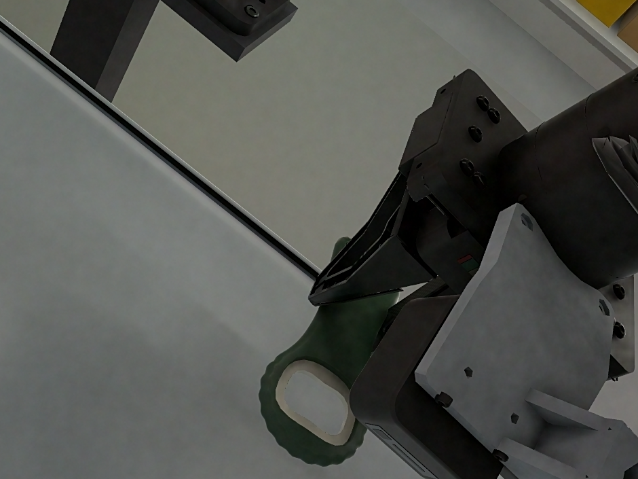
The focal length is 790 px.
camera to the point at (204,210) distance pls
Roughly 16.1 in.

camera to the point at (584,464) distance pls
Roughly 7.8 in.

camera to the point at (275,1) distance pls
Roughly 20.4 in.

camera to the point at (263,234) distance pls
Roughly 16.7 in.

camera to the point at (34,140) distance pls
Roughly 14.9 in.

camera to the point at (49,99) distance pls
Roughly 15.7 in.

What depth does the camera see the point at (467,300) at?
8.2 in or so.

